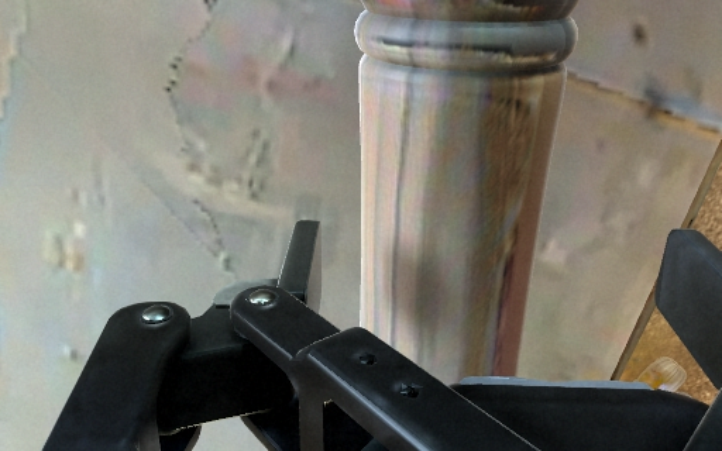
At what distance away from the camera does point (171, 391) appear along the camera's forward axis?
4.37 inches

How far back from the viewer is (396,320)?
17.3 cm

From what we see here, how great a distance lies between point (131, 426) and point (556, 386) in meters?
0.062

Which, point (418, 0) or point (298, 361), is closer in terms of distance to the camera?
point (298, 361)

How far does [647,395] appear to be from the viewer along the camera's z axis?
0.096 metres

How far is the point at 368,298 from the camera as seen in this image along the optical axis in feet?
0.595

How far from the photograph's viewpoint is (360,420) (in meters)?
0.087

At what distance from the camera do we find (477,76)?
14.1 cm

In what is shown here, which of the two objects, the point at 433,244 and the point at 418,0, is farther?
the point at 433,244

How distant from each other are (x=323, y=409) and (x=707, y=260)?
0.094 m

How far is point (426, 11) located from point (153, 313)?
0.276 feet

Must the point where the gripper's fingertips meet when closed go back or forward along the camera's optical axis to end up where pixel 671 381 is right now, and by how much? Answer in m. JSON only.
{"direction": "forward", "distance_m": 1.038}

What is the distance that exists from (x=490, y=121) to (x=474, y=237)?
29 mm

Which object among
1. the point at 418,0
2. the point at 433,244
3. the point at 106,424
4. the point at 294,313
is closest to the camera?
the point at 106,424

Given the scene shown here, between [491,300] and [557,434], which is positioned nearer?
[557,434]

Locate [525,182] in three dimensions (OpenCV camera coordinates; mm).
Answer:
(40, -11, 156)

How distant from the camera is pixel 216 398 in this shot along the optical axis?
0.376 ft

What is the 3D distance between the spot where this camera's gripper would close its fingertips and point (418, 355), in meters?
0.037

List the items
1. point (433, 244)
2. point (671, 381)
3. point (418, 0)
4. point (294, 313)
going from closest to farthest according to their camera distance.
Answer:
point (294, 313) < point (418, 0) < point (433, 244) < point (671, 381)

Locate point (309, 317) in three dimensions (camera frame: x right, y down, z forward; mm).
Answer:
(-9, 16, 110)

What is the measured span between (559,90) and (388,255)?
59 mm

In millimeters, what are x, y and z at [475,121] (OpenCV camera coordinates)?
(26, -24, 144)

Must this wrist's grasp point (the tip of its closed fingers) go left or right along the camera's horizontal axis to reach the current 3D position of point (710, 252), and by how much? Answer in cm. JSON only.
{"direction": "right", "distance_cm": 4.4}

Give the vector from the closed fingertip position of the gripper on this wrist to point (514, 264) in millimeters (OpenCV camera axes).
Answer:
(7, 7, -7)

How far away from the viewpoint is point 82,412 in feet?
0.289

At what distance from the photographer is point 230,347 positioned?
0.367 ft

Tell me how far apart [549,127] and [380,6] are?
0.050m
